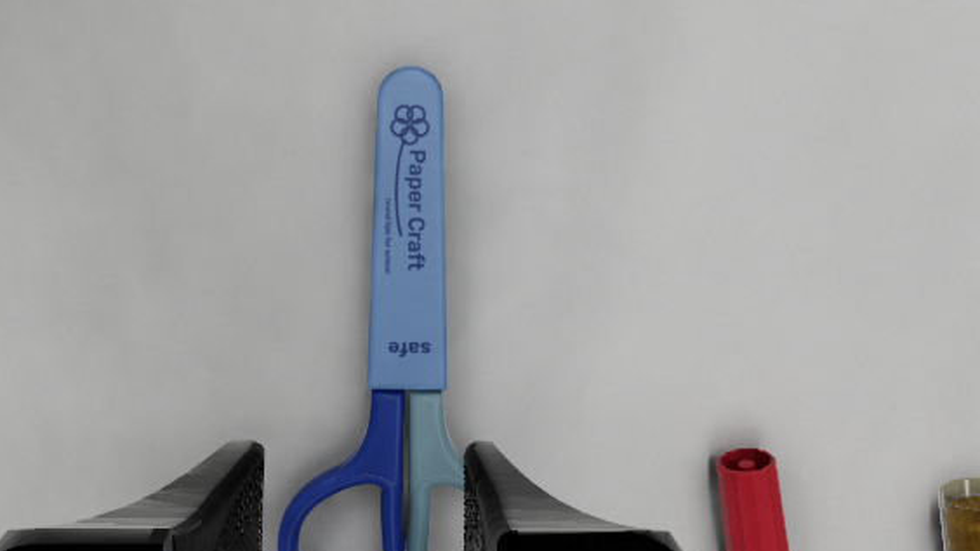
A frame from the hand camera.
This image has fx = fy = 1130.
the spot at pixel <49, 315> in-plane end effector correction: Left 0.071 m, then up 0.021 m.
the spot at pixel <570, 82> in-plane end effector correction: Right 0.042 m, then up 0.072 m.
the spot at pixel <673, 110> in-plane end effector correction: Right 0.064 m, then up 0.066 m.
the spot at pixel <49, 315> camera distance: 0.249 m.
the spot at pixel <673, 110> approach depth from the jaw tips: 0.044 m.
